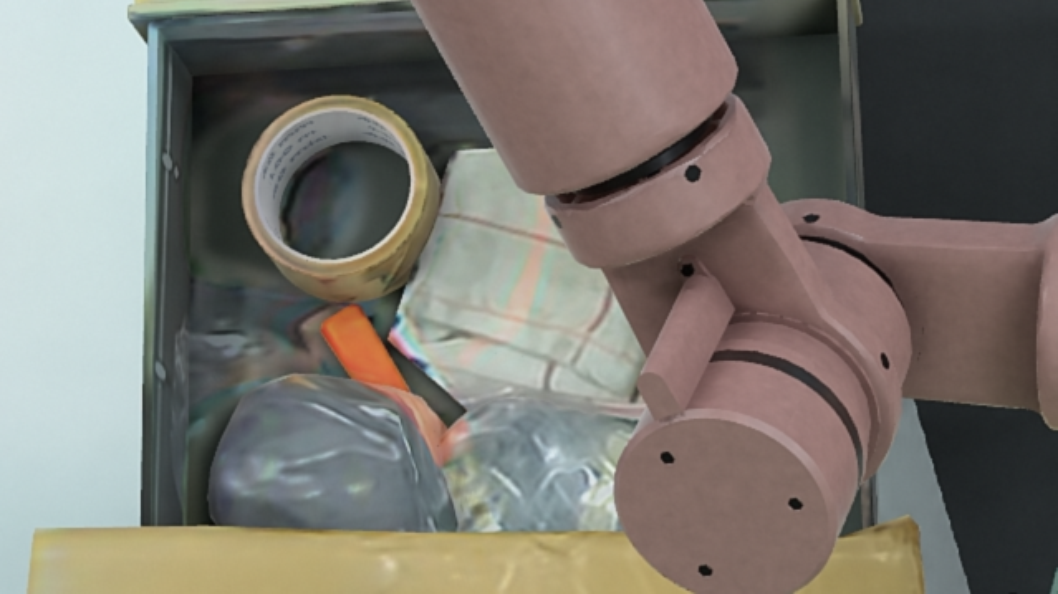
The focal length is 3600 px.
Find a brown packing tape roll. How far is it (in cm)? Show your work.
Location: (280, 143)
Opposite edges: (268, 255), (419, 142)
Size in the image = sqrt((419 - 268)^2 + (255 - 142)^2) = 189 px
Real size ≈ 9.1 cm
Distance from the camera = focal length * real size / size in the image = 3600 * 9.1 / 189 = 173.3 cm
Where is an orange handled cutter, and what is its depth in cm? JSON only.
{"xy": [356, 344], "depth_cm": 175.4}
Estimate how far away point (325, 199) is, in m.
1.793
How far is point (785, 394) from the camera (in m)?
1.018
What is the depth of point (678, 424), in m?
1.012
